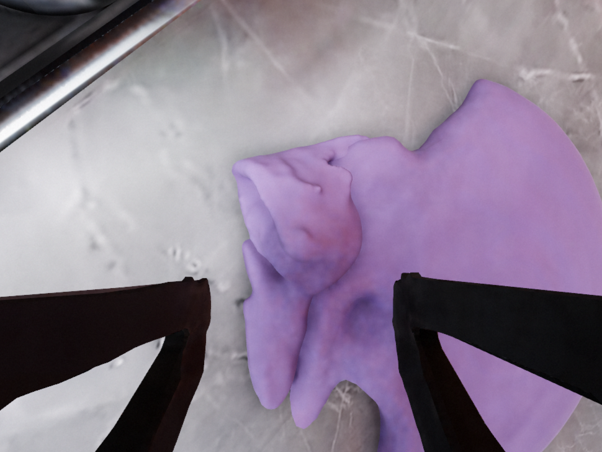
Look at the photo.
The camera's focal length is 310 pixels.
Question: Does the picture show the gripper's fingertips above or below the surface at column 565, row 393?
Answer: above

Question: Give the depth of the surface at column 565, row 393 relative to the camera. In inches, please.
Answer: 6.3

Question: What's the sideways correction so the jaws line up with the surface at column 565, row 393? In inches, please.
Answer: 5.4 right

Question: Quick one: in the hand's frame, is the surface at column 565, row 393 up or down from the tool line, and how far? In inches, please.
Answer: 3.3 down

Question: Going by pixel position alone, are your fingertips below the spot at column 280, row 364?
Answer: no

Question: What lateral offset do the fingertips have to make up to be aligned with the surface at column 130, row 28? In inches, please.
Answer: 2.8 left

